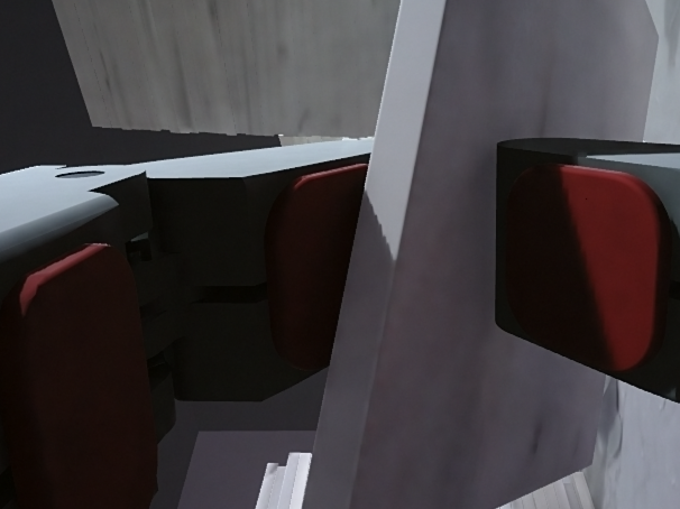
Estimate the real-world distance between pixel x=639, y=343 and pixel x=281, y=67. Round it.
It's about 22 inches.
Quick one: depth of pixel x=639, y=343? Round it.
4 inches.
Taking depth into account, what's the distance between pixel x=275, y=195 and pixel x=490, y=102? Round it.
My estimate is 2 inches.
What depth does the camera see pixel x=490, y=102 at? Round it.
Its depth is about 5 inches.
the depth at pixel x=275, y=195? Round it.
Around 4 inches.
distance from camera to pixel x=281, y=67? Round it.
About 25 inches from the camera.
